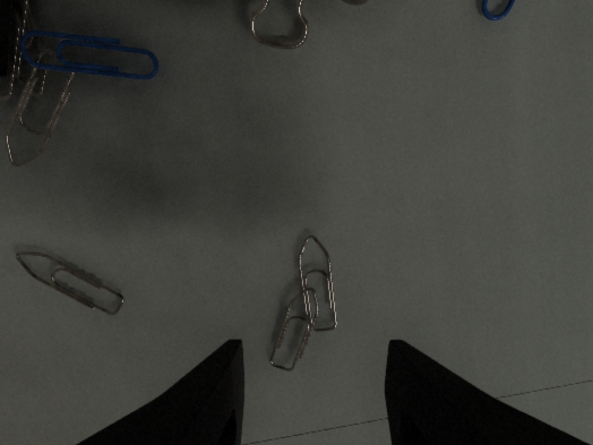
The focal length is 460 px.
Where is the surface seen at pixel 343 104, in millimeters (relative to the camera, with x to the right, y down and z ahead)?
(11, -27, 110)

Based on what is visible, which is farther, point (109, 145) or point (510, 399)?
point (510, 399)

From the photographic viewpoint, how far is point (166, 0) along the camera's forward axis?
0.102 meters

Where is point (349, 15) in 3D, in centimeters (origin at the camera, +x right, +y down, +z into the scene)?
(1.1, -4.5, 10.3)

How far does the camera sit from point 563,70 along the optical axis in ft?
0.353

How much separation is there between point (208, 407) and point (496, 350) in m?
0.104

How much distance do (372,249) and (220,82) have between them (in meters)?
0.057

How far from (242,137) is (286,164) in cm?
1.3

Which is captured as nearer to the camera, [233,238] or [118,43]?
[118,43]

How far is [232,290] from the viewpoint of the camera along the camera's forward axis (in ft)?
0.422

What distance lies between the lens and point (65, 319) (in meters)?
0.132

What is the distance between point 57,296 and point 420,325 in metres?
0.104

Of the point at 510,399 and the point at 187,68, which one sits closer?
the point at 187,68

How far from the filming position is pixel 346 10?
10.3 centimetres

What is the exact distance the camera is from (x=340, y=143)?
0.114 metres

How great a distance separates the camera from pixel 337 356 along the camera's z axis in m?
0.137

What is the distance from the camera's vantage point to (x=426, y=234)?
4.82 inches

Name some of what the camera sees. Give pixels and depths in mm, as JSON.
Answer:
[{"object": "silver paper clip", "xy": [327, 280], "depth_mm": 125}]
